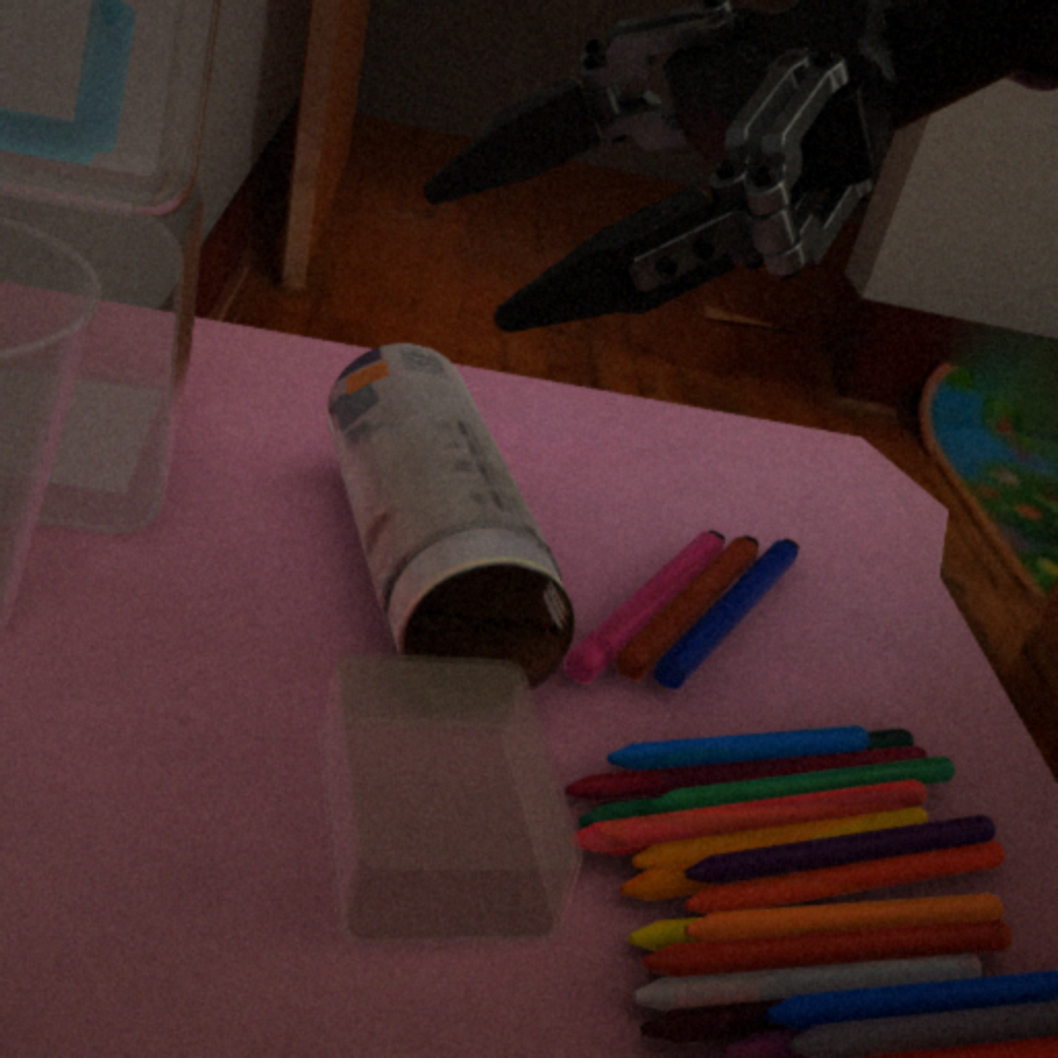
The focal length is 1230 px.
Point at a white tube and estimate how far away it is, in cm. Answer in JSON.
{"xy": [428, 499], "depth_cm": 41.9}
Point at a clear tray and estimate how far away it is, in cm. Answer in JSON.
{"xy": [416, 773], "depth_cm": 34.7}
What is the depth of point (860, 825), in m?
0.400
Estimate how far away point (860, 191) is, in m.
0.329
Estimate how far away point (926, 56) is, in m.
0.334
